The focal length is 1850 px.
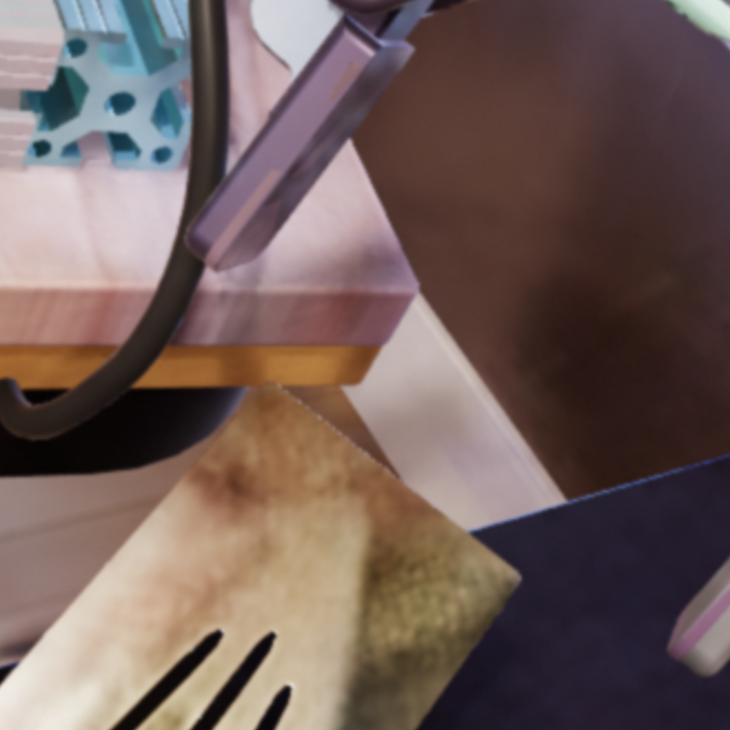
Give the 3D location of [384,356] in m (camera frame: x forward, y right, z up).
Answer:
(1.432, 0.015, 0.007)

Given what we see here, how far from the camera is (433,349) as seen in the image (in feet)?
4.54

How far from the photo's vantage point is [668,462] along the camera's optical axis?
4.051ft

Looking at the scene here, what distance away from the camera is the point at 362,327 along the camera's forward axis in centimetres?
42.0

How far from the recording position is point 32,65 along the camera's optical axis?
0.37 metres

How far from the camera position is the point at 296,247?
0.41 metres

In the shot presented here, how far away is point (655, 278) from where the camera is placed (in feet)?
3.99

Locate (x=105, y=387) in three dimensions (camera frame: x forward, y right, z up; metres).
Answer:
(0.360, -0.051, -0.004)

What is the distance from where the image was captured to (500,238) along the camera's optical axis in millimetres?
1327

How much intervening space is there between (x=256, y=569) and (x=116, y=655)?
26 mm

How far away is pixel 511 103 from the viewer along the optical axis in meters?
1.29

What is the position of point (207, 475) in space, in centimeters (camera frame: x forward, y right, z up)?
(29.4, -2.5, -1.8)

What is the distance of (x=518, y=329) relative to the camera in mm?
1329
